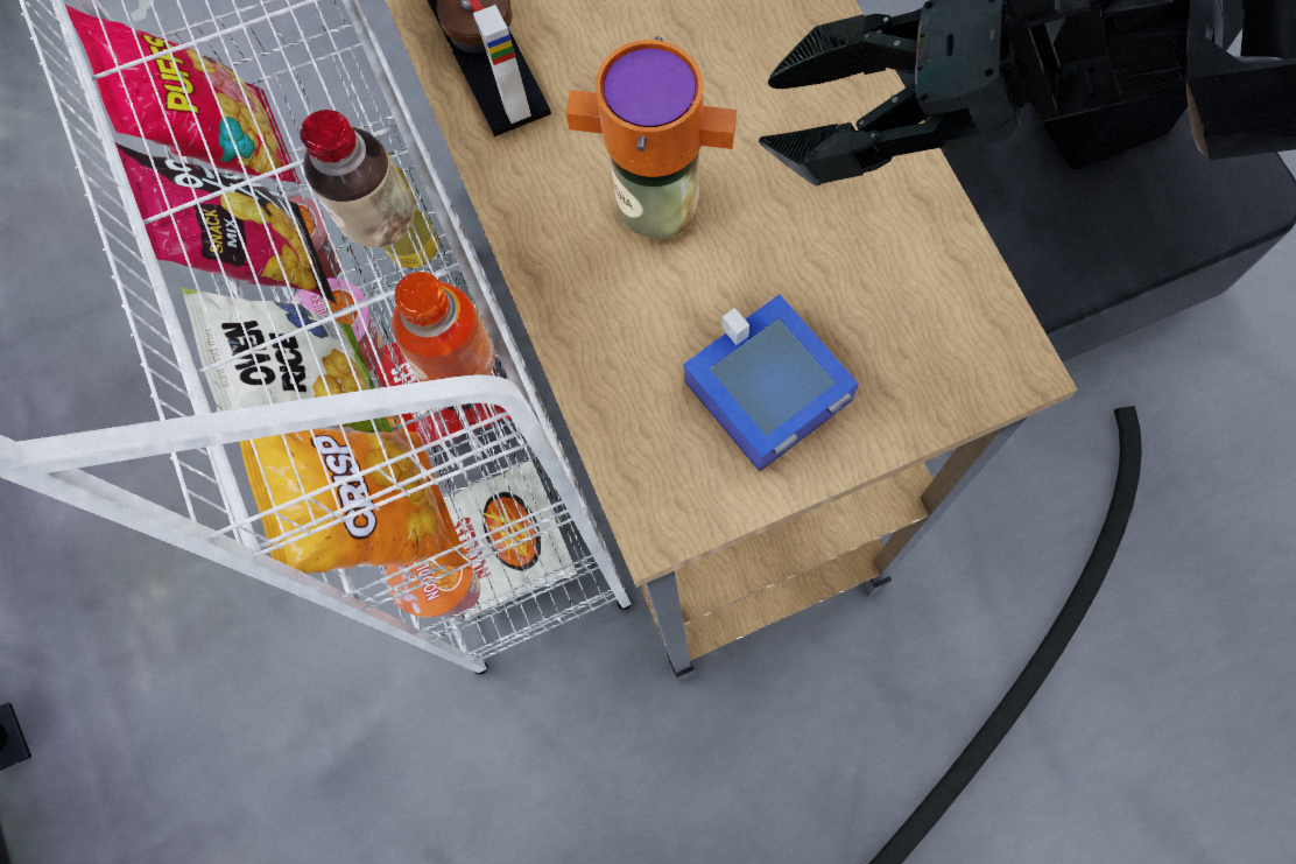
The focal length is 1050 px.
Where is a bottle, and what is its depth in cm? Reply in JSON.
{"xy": [372, 209], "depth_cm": 87.0}
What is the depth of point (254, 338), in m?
1.02
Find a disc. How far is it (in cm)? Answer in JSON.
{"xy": [659, 99], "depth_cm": 72.3}
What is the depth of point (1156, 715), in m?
1.68
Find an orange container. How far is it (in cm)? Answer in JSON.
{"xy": [683, 145], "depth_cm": 74.3}
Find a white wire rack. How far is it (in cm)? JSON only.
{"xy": [64, 456], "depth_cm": 56.6}
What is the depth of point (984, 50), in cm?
64.1
